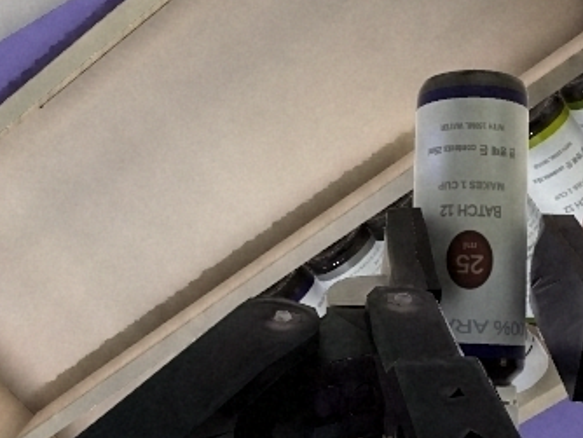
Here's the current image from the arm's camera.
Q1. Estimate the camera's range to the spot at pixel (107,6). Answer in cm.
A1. About 25.6 centimeters.

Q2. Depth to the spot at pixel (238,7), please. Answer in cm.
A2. It's roughly 25.4 centimeters from the lens.

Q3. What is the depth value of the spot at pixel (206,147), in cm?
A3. About 27.0 centimeters from the camera.

